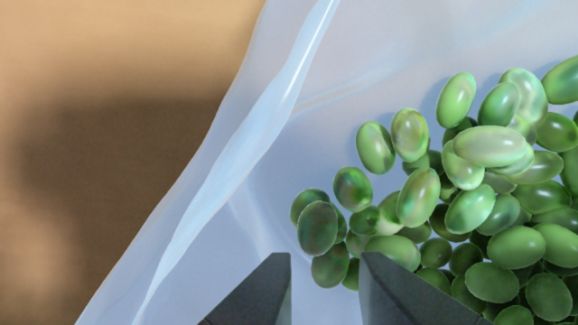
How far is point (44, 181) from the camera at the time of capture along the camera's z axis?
148 millimetres

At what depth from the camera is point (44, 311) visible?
6.47 inches

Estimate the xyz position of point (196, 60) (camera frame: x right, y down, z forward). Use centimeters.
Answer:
(-2.4, -2.7, 13.2)

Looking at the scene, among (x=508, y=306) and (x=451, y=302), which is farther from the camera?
(x=508, y=306)

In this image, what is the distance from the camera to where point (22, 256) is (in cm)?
15.8

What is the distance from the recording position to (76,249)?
155mm

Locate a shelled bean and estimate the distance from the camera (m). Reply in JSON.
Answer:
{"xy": [309, 227], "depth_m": 0.122}

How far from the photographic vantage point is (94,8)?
5.11 inches

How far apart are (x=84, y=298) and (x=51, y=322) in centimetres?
1.6

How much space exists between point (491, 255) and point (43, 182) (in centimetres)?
12.7

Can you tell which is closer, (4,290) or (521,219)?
(521,219)

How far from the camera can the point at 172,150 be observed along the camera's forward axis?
141 mm

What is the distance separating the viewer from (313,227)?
12.1 centimetres

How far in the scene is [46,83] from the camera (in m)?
0.14

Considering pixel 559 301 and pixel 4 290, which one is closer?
pixel 559 301

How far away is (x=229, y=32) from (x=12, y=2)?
0.190 feet

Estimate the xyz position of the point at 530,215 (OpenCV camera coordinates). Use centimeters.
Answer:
(6.3, 1.4, 13.0)

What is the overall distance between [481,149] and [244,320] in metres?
0.07
